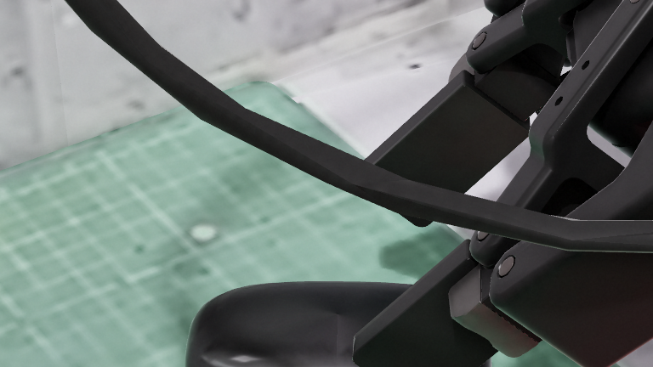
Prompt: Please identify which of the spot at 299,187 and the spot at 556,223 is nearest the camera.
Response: The spot at 556,223

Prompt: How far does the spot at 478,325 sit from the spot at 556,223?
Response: ~5.8 centimetres

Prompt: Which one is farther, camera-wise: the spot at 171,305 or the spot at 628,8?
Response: The spot at 171,305

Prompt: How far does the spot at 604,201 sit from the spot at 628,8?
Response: ~4.8 centimetres

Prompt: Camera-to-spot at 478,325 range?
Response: ~39.7 centimetres

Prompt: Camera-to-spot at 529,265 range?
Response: ~37.3 centimetres

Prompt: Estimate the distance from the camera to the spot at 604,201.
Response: ~36.3 centimetres

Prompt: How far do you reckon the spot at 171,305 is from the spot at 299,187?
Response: ~6.1 centimetres

